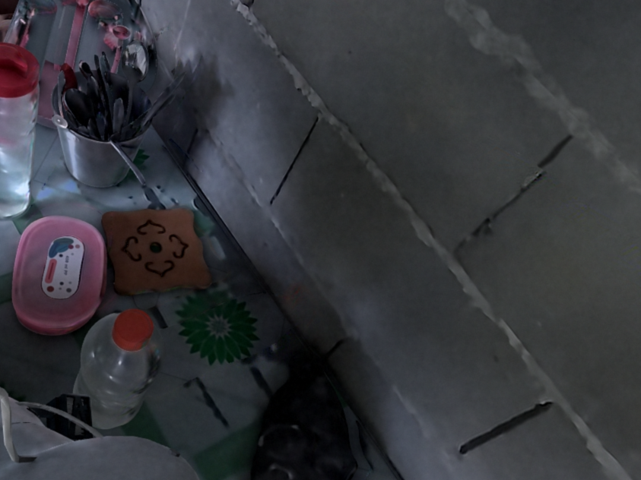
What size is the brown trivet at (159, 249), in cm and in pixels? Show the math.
True size: about 14.5 cm
Edge pixels: (107, 254), (202, 245)
Size in the image = sqrt((202 - 107)^2 + (254 - 245)^2) = 95 px
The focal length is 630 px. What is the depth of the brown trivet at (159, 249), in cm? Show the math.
Distance from the camera = focal length * true size / size in the image = 630 * 14.5 / 95 = 96.2 cm
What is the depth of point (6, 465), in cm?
28.3
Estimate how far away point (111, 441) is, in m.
0.263
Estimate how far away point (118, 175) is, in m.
0.969
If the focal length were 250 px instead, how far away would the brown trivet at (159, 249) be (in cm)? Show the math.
Distance from the camera = focal length * true size / size in the image = 250 * 14.5 / 95 = 38.2 cm
